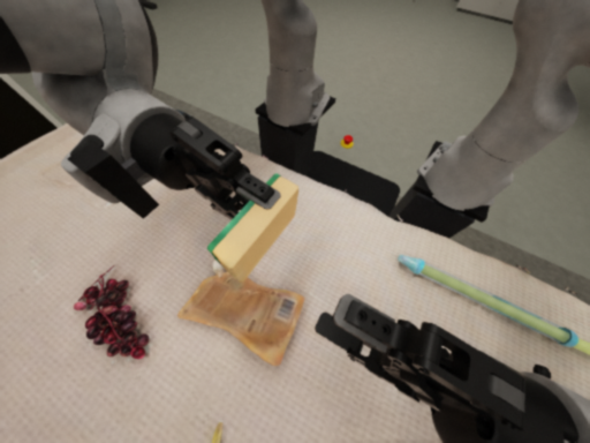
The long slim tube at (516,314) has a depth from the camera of 38.7 centimetres.
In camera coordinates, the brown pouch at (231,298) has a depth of 37.8 centimetres.
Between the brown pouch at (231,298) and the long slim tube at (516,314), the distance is 50.5 centimetres.
